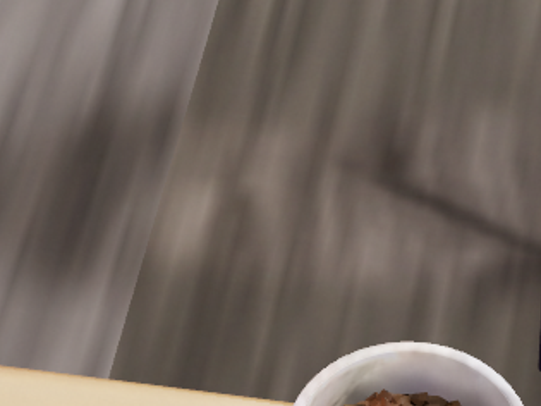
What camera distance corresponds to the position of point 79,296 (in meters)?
2.218

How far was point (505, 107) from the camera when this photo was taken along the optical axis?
2.329m

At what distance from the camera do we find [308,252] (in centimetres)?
223.3

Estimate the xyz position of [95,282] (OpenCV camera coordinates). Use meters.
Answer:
(-0.167, 0.076, 2.227)

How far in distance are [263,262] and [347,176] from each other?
5.12 inches

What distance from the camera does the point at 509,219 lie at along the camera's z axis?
2241 millimetres

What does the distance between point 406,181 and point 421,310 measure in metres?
0.155

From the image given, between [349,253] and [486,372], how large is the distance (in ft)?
4.698

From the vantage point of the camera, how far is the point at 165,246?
224.9 cm

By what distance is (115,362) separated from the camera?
2168 mm

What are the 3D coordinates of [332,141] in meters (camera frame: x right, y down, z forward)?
(0.061, -0.060, 2.317)

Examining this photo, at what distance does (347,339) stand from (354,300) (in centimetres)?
4.5

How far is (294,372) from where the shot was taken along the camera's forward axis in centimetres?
214.7

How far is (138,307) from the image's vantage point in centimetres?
220.6

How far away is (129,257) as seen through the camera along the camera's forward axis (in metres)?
2.244

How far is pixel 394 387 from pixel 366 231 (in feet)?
4.678

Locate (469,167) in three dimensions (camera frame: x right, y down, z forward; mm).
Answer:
(193, -34, 2284)
